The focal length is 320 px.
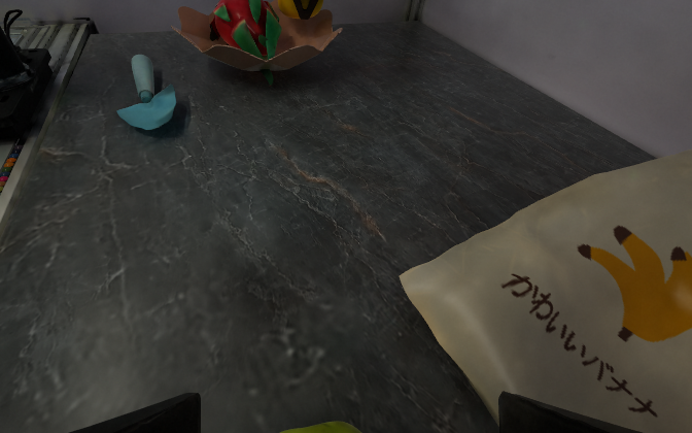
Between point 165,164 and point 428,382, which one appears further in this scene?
point 165,164

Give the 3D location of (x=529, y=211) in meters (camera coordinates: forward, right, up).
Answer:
(0.211, 0.119, 0.003)

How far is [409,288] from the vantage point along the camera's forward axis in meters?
0.199

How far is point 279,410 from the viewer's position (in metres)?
0.186

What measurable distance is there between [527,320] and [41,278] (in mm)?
323

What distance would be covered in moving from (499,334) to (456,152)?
0.263m

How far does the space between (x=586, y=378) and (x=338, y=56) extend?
22.48 inches

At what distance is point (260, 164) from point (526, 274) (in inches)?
10.39

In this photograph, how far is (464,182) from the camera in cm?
34.9

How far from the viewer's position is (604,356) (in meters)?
0.173

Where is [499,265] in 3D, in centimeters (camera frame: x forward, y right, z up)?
(19.0, 8.9, -2.8)

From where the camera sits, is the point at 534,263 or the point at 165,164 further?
the point at 165,164

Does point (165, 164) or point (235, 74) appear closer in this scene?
point (165, 164)

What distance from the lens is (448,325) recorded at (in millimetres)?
187

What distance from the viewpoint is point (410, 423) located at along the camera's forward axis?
0.190 meters

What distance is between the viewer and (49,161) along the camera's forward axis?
309mm

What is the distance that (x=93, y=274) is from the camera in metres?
0.231
